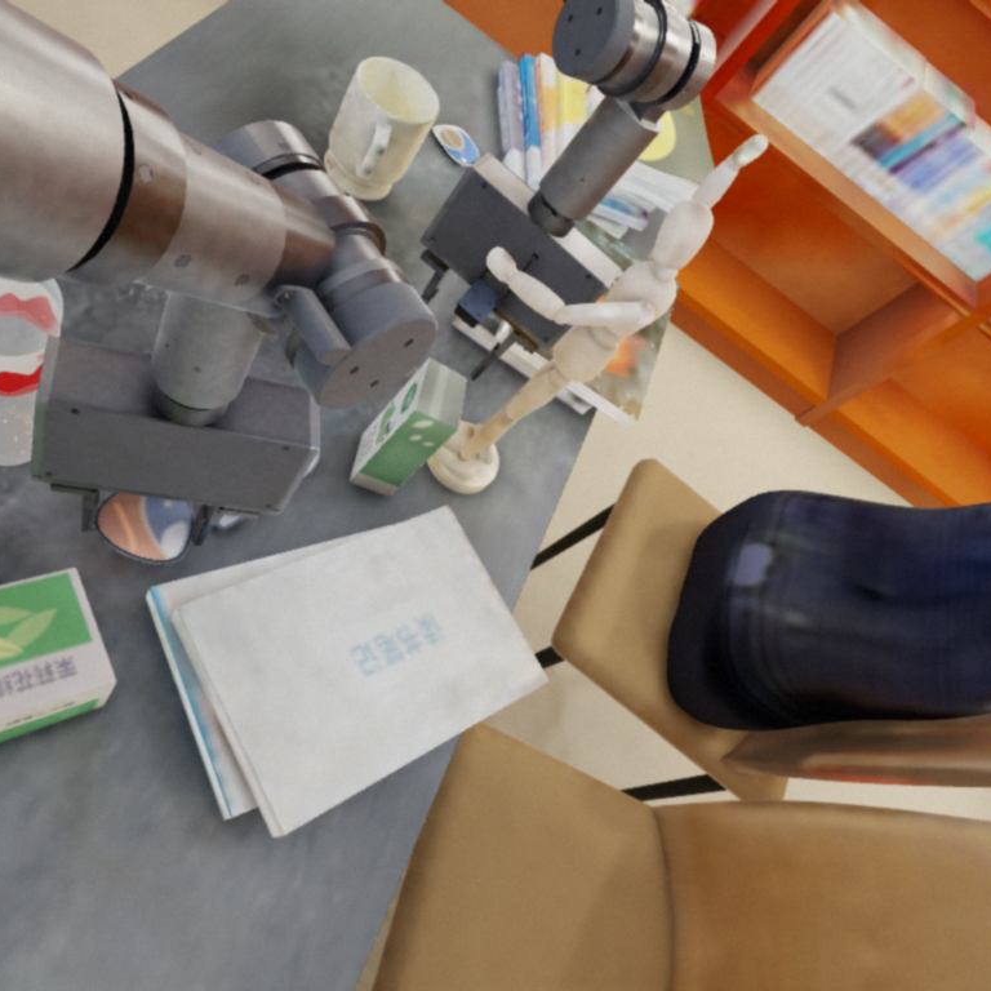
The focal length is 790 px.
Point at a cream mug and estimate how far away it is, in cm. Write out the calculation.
Position in the image: (392, 94)
Opposite edges: (339, 110), (417, 150)
Apparent size = √((417 − 339)² + (150 − 110)²) = 88 px
True size ≈ 8.6 cm
Distance = focal length × true size / apparent size = 790 × 8.6 / 88 = 77.2 cm
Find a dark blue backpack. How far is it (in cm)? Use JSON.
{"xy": [795, 564], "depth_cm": 101.6}
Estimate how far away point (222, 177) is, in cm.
23.0
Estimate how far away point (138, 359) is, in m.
0.434
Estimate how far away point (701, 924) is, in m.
0.912
